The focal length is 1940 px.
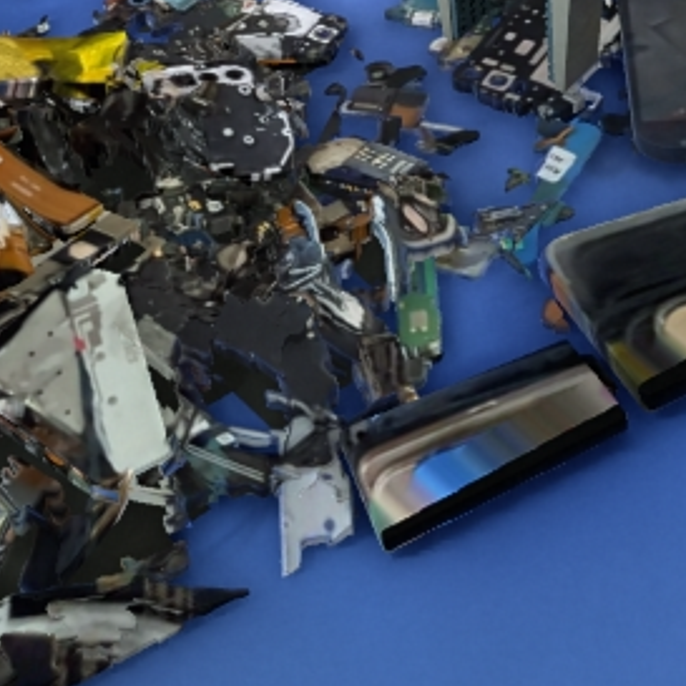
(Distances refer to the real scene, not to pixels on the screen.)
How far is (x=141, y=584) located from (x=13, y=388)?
7.1 cm

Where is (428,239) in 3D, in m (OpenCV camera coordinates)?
(0.028, -0.034, 0.645)

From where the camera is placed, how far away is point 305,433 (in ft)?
1.994

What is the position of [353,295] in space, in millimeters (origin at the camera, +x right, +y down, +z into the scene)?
(3, -16, 639)

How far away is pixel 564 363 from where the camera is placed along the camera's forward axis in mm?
608

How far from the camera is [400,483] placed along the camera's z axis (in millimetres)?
586

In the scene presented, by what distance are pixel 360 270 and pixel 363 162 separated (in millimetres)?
43

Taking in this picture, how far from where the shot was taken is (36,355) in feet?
1.946

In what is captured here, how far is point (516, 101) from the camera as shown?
0.691 metres

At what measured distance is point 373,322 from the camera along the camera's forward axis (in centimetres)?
63.0

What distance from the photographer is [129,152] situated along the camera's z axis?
25.92 inches

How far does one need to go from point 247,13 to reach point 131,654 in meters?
0.271

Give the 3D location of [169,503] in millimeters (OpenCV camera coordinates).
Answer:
(-52, 48, 584)

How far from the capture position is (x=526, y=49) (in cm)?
70.8

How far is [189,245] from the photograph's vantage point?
2.122ft

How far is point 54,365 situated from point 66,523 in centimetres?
4.8

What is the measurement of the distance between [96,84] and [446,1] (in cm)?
12.7
